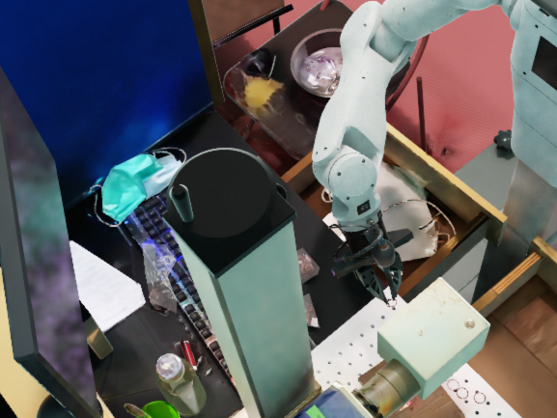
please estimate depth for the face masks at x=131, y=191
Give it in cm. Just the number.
173
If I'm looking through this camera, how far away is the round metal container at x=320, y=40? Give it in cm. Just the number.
232
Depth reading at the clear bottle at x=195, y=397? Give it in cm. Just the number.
149
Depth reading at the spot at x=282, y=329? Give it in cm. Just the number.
103
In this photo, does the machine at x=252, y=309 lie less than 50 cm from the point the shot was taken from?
No.
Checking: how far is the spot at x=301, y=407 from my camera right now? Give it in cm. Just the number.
132
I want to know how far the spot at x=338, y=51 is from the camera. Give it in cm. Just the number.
232
